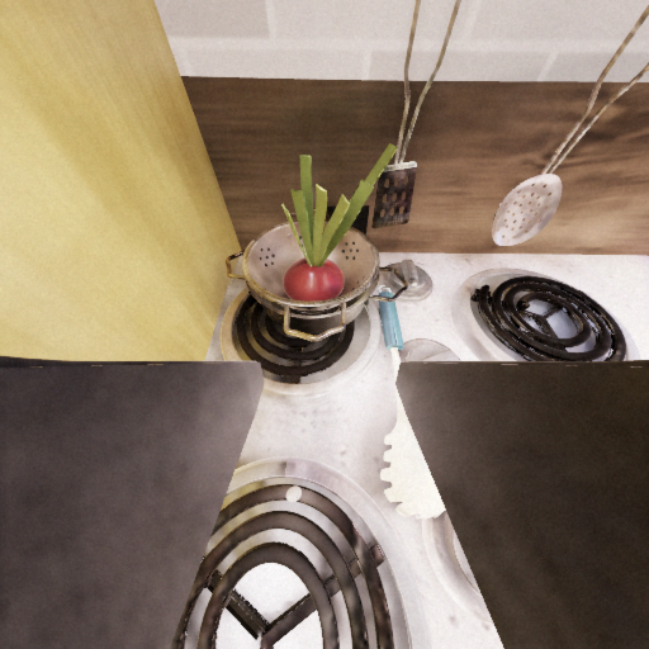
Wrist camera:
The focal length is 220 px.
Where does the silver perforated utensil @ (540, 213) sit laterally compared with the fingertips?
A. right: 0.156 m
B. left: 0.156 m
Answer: A
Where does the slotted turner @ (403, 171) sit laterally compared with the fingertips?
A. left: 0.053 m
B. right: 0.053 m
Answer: B
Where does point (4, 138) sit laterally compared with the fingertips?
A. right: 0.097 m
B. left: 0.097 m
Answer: B
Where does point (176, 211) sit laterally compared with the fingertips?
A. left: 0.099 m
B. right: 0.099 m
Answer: A
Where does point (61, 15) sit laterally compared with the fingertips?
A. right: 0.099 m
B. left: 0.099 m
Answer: B
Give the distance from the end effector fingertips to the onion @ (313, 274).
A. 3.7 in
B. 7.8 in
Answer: A
